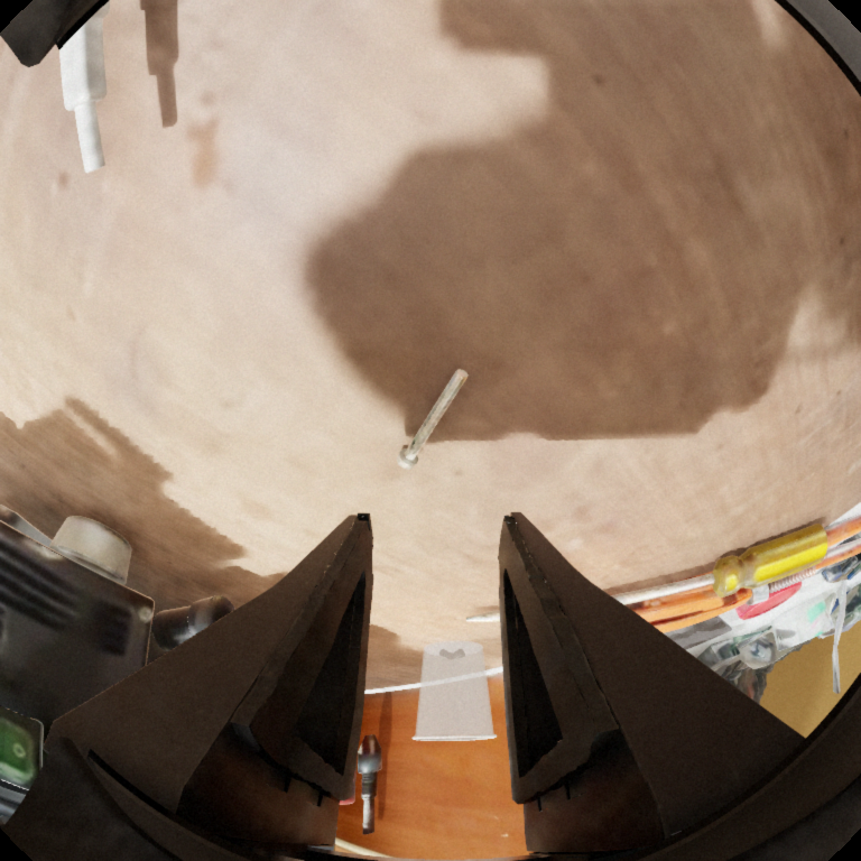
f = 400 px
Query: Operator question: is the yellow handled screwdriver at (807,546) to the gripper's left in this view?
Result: No
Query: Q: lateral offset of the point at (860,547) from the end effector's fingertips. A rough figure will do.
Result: Right 35 centimetres
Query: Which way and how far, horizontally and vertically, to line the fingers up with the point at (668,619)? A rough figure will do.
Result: Right 15 centimetres and down 14 centimetres
